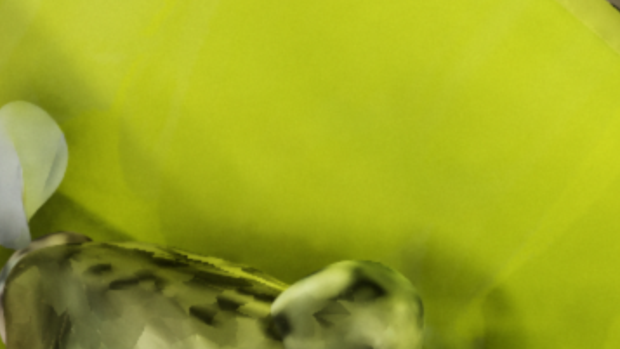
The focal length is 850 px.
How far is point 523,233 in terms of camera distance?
0.323 ft

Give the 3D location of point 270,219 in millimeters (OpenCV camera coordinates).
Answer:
(-6, 7, 122)

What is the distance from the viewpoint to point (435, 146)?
95 millimetres

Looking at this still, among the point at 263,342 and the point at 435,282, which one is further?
the point at 435,282

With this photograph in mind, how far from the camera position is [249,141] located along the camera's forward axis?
0.111 meters

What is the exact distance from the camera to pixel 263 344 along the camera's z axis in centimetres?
9.5

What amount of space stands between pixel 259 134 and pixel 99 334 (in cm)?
3.2

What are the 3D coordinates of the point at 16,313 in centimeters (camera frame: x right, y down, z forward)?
(-3.6, 1.7, 10.2)

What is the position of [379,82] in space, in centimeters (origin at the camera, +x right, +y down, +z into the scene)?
(0.7, -1.0, 9.0)

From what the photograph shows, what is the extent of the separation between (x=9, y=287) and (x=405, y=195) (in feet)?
0.165

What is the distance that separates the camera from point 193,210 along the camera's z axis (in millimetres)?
128

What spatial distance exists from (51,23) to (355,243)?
5.0cm

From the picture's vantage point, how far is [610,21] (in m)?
0.064

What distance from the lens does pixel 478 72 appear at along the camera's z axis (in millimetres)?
80

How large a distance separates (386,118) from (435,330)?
0.041 metres

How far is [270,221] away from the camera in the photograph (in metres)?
0.123

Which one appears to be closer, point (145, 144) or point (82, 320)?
point (82, 320)

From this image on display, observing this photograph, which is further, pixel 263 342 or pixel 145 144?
pixel 145 144

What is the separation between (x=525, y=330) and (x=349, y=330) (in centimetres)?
3.0

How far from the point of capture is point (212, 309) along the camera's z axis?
0.098 meters
